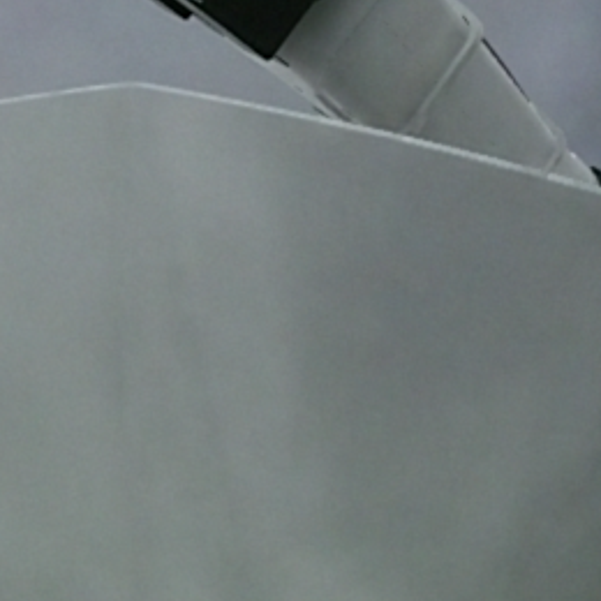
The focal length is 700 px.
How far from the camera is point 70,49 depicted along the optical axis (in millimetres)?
607

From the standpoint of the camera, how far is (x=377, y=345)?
102 mm

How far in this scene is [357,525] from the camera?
12.6cm

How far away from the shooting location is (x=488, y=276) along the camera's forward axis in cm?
8.7

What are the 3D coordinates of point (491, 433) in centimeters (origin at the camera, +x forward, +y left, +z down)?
(9.9, -2.8, 2.0)

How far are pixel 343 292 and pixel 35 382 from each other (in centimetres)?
6.6

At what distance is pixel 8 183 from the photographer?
0.11 metres

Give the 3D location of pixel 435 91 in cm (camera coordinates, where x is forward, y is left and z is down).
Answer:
(21.4, -4.4, -6.7)

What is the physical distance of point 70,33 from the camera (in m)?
0.60

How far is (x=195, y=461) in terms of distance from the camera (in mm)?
141

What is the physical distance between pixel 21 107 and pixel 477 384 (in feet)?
0.26

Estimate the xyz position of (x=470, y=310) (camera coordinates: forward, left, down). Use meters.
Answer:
(0.090, -0.022, 0.002)

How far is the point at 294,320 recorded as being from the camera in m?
0.11

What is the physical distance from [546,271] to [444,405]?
0.092 ft

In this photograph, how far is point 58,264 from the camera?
0.12 metres
